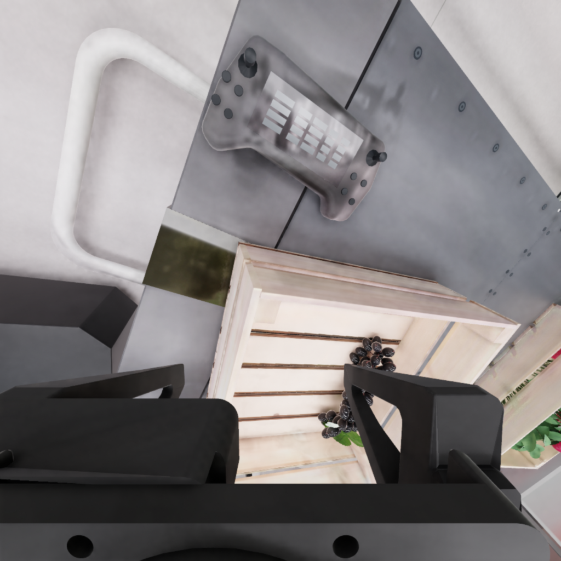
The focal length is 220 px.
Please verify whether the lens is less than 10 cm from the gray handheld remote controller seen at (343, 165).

no

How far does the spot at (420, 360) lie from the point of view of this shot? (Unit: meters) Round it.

approximately 0.42 m

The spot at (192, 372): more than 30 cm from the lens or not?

yes

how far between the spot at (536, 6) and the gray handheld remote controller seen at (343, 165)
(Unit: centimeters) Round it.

approximately 111 cm

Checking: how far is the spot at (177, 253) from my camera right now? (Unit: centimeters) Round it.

approximately 29 cm

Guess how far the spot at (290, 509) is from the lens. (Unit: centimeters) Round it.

approximately 3 cm

